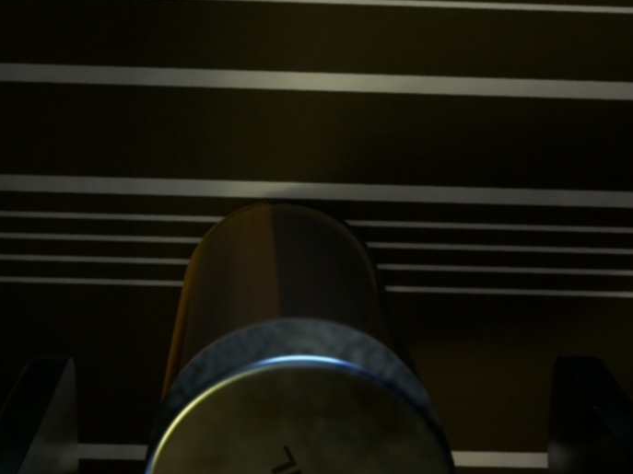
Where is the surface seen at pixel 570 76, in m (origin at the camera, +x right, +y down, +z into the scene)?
(0.055, -0.034, 0.223)

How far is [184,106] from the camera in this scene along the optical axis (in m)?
0.22

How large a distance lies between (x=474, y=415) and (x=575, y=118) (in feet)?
0.24

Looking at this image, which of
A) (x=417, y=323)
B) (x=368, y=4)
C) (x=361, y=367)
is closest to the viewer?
(x=361, y=367)

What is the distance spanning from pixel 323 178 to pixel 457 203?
0.03m

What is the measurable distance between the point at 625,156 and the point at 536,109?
0.075ft

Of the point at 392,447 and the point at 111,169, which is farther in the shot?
the point at 111,169

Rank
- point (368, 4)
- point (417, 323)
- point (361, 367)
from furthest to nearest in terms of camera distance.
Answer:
point (417, 323) > point (368, 4) > point (361, 367)

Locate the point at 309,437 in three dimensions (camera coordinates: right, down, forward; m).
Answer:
(-0.001, 0.027, 0.142)

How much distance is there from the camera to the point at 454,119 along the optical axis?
0.734 feet

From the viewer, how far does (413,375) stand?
0.498ft

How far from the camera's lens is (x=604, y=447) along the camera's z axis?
13.1cm

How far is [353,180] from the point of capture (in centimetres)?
22.7

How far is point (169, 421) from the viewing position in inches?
5.53

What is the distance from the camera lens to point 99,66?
21.6 cm

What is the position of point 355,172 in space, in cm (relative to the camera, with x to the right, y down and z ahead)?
(0.8, -1.4, 22.6)

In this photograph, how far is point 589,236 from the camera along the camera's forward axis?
0.23m

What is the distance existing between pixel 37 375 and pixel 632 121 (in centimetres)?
14.3

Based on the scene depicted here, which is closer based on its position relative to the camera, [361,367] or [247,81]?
[361,367]

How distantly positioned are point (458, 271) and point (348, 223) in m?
0.03

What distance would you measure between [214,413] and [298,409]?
1.1 centimetres

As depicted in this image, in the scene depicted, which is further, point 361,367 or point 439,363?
point 439,363

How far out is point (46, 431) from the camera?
5.21 inches
